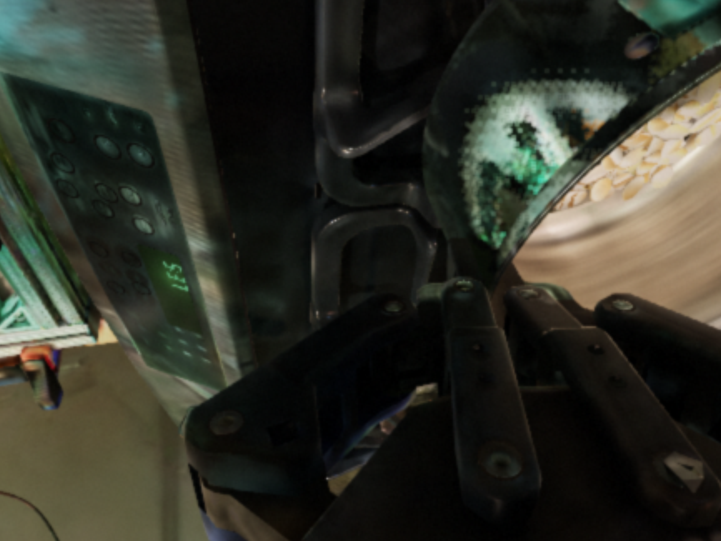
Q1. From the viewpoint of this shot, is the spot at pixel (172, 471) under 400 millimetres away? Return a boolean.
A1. False

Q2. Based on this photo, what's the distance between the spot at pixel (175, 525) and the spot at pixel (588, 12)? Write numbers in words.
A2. One thousand twenty-one millimetres

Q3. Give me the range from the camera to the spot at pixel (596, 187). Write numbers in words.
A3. Two hundred forty-four millimetres

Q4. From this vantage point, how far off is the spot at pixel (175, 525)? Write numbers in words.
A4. Nine hundred twenty-one millimetres

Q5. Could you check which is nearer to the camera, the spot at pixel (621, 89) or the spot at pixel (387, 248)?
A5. The spot at pixel (621, 89)

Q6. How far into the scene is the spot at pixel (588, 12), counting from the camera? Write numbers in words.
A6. One hundred twenty-five millimetres

